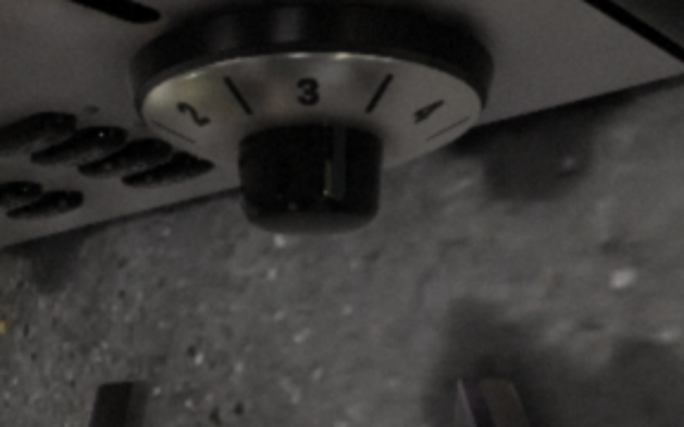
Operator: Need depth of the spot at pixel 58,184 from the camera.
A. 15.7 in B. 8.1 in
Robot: B
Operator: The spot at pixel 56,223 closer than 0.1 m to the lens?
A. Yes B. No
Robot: B
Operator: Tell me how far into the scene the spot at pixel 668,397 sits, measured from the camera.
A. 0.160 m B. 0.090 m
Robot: A
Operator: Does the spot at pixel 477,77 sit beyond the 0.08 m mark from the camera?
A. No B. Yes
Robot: B
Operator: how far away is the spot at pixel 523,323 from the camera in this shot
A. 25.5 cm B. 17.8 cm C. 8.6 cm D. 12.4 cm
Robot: B
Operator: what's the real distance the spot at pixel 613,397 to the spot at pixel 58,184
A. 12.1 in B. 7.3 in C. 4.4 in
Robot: C
